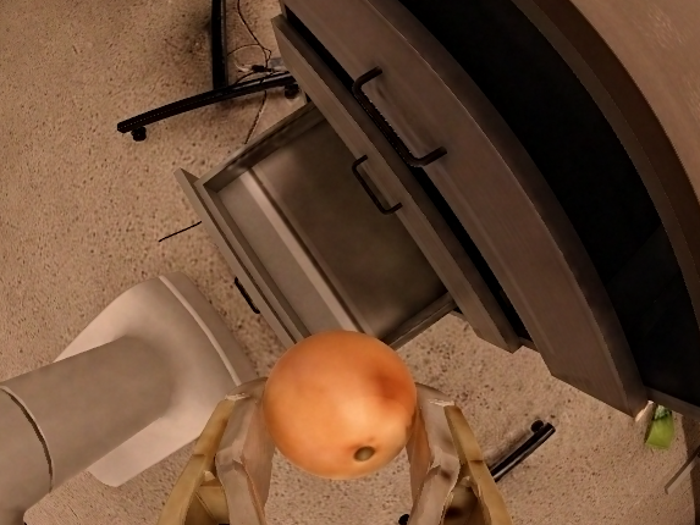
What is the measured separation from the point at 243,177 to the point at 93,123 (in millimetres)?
725

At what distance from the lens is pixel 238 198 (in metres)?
0.781

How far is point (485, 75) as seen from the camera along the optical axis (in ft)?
1.038

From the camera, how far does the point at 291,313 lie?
731 millimetres

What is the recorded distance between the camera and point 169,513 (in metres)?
0.064

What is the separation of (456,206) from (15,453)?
1.728 ft

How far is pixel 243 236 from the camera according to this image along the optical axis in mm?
772

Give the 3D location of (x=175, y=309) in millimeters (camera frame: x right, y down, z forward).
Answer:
(-387, 103, 723)

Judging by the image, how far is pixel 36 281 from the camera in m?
0.940

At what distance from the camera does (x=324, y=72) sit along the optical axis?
0.438 metres

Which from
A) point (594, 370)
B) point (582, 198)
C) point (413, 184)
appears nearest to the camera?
point (594, 370)

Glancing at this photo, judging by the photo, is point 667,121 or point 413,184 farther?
point 413,184

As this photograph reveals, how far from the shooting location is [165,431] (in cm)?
63.9

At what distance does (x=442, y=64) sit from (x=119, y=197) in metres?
1.084

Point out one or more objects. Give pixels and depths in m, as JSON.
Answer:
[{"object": "orange", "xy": [320, 397], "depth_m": 0.098}]

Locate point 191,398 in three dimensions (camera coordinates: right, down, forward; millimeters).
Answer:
(-325, 277, 646)

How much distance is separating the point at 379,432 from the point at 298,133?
770mm

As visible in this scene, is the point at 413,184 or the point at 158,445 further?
the point at 158,445
